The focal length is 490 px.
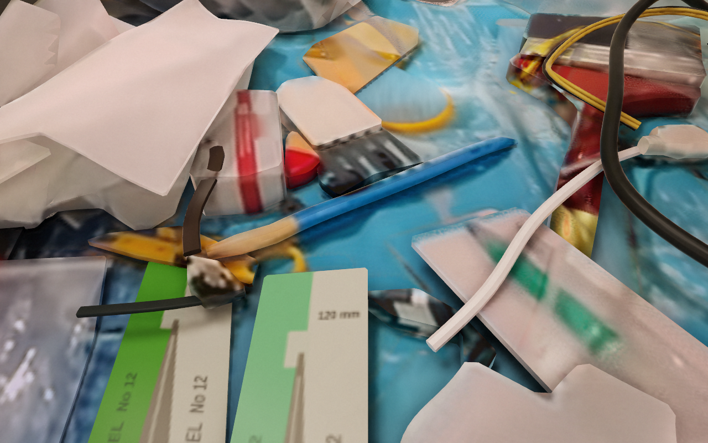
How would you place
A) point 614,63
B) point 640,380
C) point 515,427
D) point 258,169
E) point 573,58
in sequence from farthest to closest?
1. point 573,58
2. point 614,63
3. point 258,169
4. point 640,380
5. point 515,427

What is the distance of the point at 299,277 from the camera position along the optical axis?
180 mm

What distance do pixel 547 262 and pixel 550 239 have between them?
0.012 m

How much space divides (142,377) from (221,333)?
0.029 m

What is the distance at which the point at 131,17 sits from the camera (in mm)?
400

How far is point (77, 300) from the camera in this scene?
18.7 cm

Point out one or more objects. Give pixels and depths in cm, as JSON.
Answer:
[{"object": "white cable", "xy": [588, 175], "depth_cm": 20.4}, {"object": "flat tan-orange card", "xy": [349, 49], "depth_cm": 34.4}, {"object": "long blue rod", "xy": [217, 251], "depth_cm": 19.5}]

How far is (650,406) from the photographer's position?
0.124 m

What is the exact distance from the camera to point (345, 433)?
14.0cm

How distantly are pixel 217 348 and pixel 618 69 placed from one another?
221 mm

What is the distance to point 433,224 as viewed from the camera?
220 millimetres

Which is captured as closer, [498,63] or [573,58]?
[573,58]

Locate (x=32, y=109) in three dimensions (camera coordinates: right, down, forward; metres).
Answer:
(-0.134, -0.047, 0.205)

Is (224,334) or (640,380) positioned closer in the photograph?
(640,380)

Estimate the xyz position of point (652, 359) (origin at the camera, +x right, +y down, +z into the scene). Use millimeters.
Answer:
(93, 43, 154)

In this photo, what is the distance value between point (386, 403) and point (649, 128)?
218 millimetres

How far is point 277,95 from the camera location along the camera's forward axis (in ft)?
0.919

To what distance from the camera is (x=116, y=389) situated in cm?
16.3
